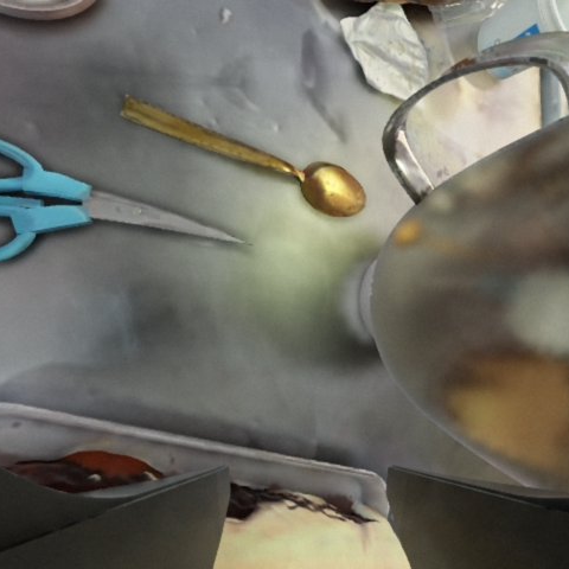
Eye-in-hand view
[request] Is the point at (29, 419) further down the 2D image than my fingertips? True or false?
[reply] false
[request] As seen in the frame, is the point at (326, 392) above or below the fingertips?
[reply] above
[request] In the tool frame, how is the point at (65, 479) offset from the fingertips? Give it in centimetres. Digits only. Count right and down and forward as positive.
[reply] -12.8, 5.6, 5.0
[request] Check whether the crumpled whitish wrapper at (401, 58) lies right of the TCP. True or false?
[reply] true
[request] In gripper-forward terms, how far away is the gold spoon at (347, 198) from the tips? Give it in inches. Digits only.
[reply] 8.2
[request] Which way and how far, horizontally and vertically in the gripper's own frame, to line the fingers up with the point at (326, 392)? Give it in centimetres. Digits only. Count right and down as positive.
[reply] 2.5, 7.5
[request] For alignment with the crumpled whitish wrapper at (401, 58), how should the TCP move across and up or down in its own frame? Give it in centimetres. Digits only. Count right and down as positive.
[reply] 10.4, -22.8
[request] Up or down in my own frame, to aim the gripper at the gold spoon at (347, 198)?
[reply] up
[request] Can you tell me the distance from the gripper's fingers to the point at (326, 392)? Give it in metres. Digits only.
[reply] 0.174
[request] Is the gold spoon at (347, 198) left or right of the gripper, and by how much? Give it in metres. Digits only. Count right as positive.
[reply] 0.045
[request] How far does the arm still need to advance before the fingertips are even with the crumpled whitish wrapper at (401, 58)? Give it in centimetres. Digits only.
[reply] 27.5
